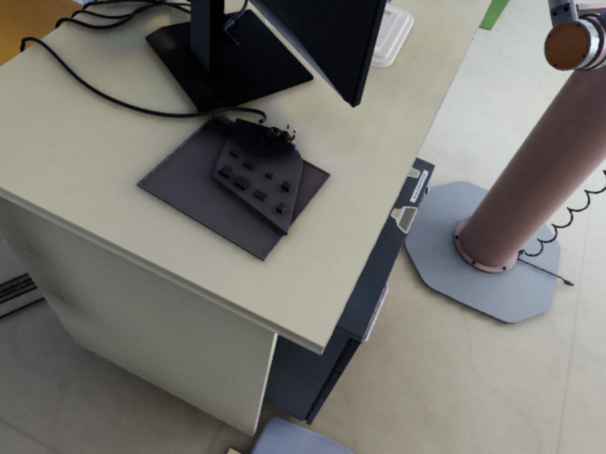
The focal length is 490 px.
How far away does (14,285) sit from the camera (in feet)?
4.320

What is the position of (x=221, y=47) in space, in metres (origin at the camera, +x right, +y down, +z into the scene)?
(-0.121, -0.266, 0.731)

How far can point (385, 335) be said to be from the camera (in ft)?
4.526

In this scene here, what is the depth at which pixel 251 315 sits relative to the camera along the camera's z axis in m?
0.565

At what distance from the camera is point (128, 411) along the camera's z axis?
1.183 m

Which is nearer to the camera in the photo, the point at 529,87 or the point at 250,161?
the point at 250,161

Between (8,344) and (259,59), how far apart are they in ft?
3.209

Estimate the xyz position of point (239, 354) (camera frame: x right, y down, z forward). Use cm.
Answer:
(-10.0, 20.0, 77.4)

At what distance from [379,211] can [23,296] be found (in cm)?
108.2

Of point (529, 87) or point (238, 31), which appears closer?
point (238, 31)

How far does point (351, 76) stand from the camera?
600 millimetres

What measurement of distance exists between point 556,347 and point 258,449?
909mm

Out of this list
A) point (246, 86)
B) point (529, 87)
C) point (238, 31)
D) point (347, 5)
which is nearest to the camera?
point (347, 5)

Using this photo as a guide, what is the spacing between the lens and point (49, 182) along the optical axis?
62.2 cm

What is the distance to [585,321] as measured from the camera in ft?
4.888

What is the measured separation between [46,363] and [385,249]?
0.918 meters

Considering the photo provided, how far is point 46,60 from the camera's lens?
29.31 inches
